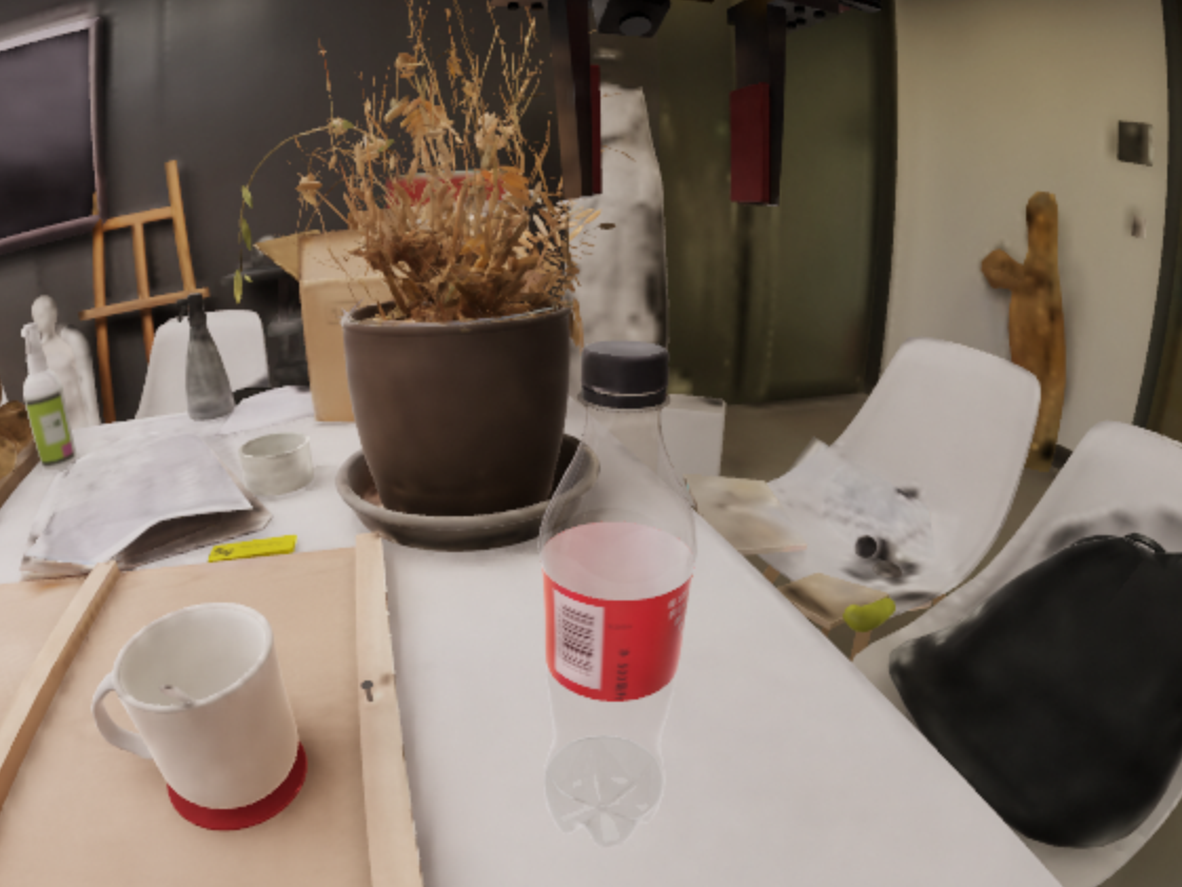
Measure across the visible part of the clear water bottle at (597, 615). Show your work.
Real size: about 5.4 cm
Endpoints: (544, 615), (684, 615)
Size in pixels = 684 - 544 = 140 px
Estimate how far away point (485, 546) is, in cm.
57.4
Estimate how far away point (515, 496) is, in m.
0.60
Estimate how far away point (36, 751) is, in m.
0.32
